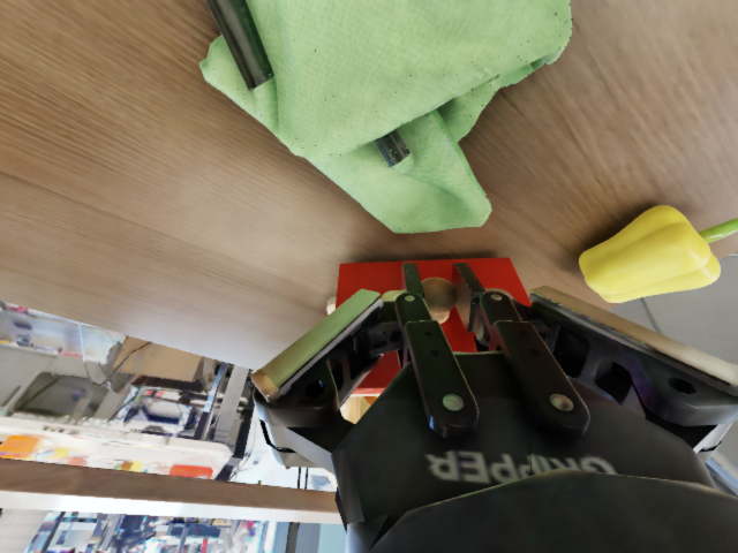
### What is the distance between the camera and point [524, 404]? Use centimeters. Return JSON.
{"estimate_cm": 7.9}

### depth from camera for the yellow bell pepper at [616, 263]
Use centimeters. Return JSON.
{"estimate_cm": 18.1}

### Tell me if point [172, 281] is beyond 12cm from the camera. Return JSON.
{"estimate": true}

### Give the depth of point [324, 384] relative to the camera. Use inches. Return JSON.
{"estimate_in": 3.3}

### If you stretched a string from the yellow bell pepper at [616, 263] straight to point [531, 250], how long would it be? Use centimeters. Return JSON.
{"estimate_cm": 4.7}

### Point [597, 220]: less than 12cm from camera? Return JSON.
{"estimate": false}

